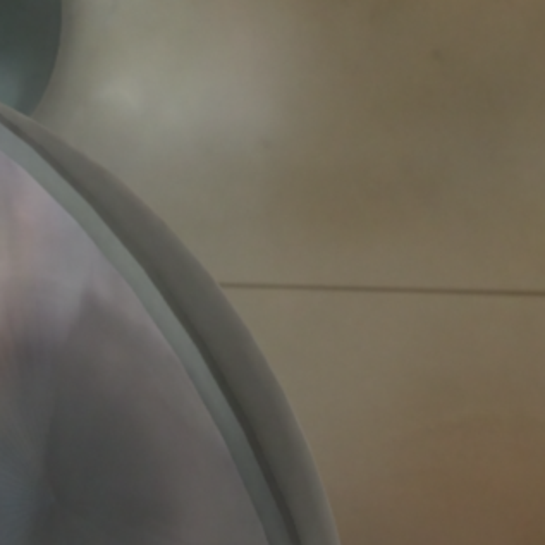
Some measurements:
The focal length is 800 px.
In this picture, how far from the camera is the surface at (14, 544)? 16.6 centimetres
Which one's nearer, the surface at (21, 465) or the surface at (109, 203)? the surface at (109, 203)
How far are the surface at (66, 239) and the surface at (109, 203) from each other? 5.1 centimetres
